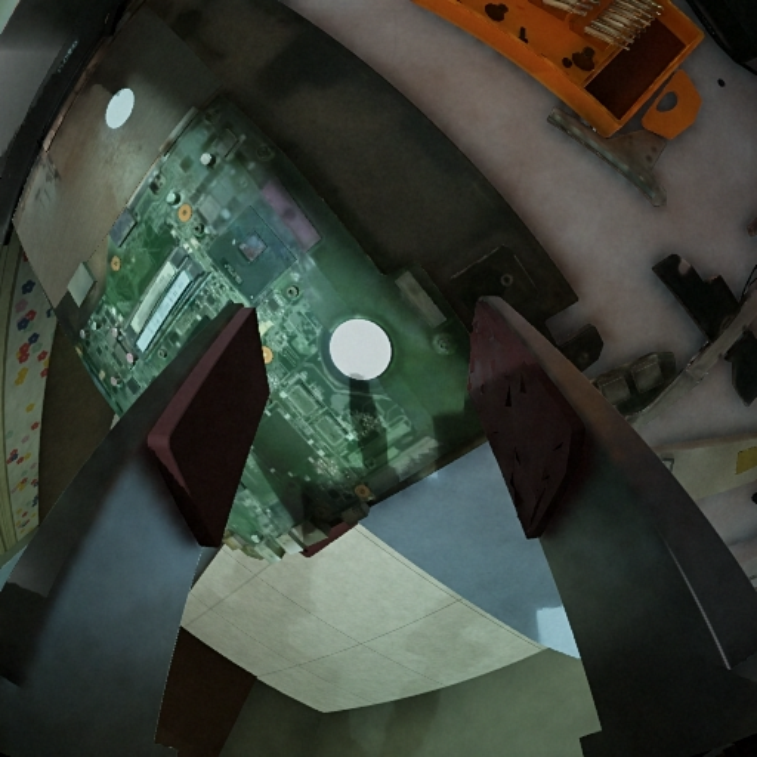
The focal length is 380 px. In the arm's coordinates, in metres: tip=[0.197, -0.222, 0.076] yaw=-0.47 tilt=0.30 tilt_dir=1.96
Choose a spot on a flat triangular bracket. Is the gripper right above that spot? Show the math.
Flat triangular bracket: at (633, 154)
Going straight down, the gripper lands at: (409, 296)
Gap right in the image ~ 0.105 m
Gap up in the image ~ 0.074 m
Image right, in the arm's axes = (cos(yaw), sin(yaw)) = (cos(-0.47), sin(-0.47)) = (0.892, -0.453)
Image up, in the arm's axes = (-sin(yaw), cos(yaw)) = (0.453, 0.892)
Move = gap right * image right + gap up * image up = 0.105 * (0.892, -0.453) + 0.074 * (0.453, 0.892) = (0.127, 0.018) m
Goal = tip + move = (0.197, -0.222) + (0.127, 0.018) = (0.324, -0.204) m
Length of the move = sqrt(0.127**2 + 0.018**2) = 0.128 m
Lined up (within 0.02 m)? 0.128 >= 0.02, so no
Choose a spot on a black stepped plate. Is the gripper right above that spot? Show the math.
Black stepped plate: at (700, 297)
Going straight down, the gripper lands at: (409, 296)
Gap right in the image ~ 0.144 m
Gap up in the image ~ 0.010 m
Image right, in the arm's axes = (cos(yaw), sin(yaw)) = (cos(-0.47), sin(-0.47)) = (0.892, -0.453)
Image up, in the arm's axes = (-sin(yaw), cos(yaw)) = (0.453, 0.892)
Move = gap right * image right + gap up * image up = 0.144 * (0.892, -0.453) + 0.010 * (0.453, 0.892) = (0.133, -0.056) m
Goal = tip + move = (0.197, -0.222) + (0.133, -0.056) = (0.330, -0.278) m
Length of the move = sqrt(0.133**2 + (-0.056)**2) = 0.144 m
Lined up (within 0.02 m)? 0.144 >= 0.02, so no
